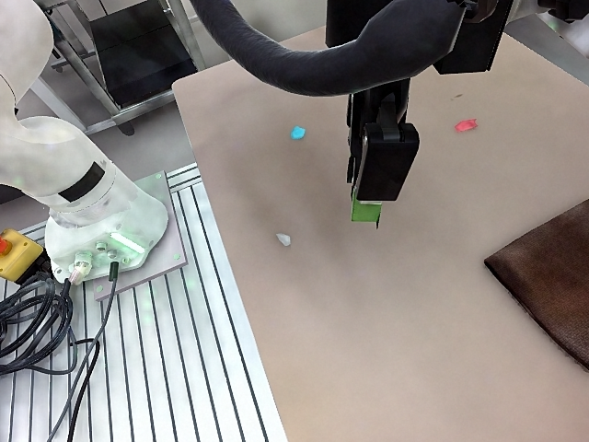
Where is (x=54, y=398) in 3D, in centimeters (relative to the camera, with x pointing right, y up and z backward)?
(-37.4, -27.6, -48.5)

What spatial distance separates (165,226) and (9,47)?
0.34m

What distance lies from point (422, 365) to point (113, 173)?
0.50 m

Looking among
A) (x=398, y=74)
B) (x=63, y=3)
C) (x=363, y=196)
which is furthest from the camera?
(x=63, y=3)

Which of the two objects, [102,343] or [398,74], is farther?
[102,343]

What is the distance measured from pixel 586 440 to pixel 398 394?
6.25 inches

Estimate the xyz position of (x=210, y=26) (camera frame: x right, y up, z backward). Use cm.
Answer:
(-4.8, 11.1, -17.7)

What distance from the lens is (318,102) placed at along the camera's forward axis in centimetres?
53.8

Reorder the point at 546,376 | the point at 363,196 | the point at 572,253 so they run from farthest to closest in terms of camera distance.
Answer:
the point at 572,253, the point at 546,376, the point at 363,196

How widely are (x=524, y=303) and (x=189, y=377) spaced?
456mm

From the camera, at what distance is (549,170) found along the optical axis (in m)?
0.41

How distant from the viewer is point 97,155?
45.3 cm

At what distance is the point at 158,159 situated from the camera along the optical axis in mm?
1791

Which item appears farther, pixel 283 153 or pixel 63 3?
pixel 63 3

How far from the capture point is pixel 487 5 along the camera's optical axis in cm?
9.2

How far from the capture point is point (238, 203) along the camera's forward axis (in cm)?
45.1

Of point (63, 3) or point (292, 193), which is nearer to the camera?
point (292, 193)

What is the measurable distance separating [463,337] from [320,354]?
15.1 centimetres

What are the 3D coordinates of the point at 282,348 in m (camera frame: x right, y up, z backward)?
(-0.013, -0.141, -0.343)

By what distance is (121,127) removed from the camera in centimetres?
184.5

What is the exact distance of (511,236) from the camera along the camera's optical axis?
374mm

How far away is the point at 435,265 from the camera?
36.8 centimetres

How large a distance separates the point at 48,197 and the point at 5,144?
109mm
